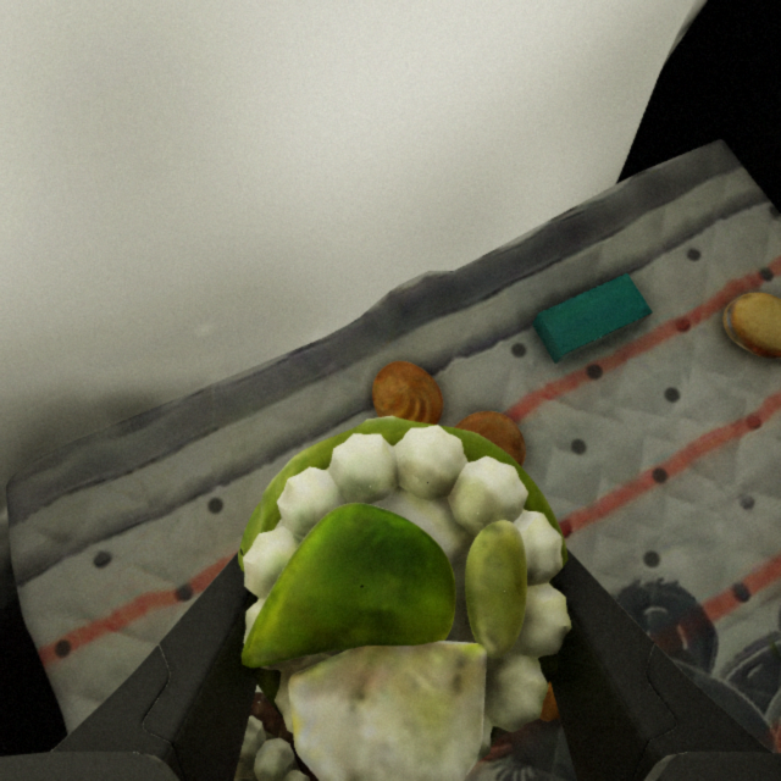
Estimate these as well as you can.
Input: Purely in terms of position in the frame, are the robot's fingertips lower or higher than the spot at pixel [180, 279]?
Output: lower
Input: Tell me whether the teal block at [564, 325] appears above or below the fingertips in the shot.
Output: above
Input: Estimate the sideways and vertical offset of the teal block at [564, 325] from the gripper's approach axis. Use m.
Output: 0.098 meters to the right / 0.049 meters down
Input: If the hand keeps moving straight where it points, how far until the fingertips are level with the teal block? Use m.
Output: 0.216 meters
